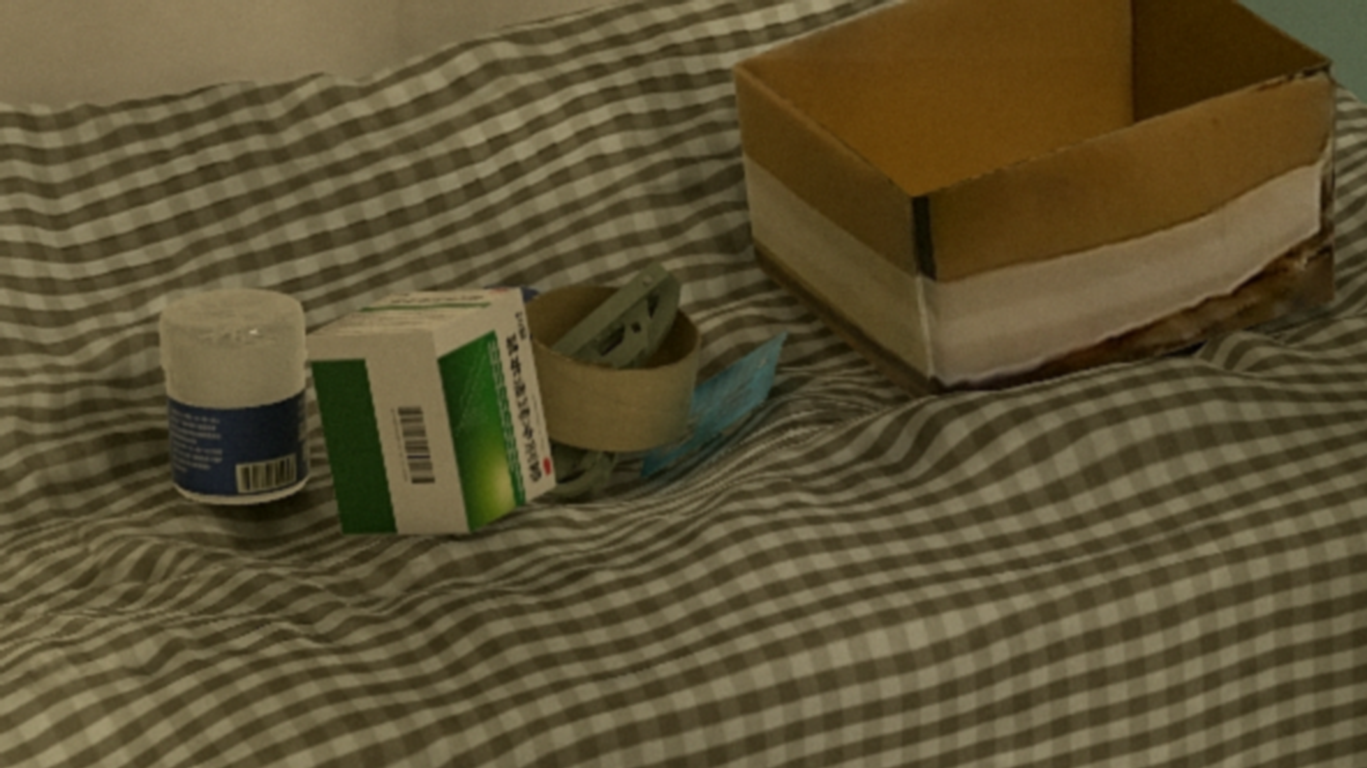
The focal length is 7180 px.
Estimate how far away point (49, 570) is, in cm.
308.4
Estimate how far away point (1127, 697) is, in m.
3.01
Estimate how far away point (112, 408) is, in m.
3.21
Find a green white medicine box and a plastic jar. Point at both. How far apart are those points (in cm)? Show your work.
Green white medicine box: pixel (426, 373), depth ≈ 302.2 cm
Plastic jar: pixel (241, 368), depth ≈ 310.3 cm
Difference in the image plane ≈ 8.5 cm
Depth difference = 310.3 − 302.2 = 8.1 cm
Distance = √(difference in the image plane² + depth difference²) = √(8.5² + 8.1²) = 11.7 cm
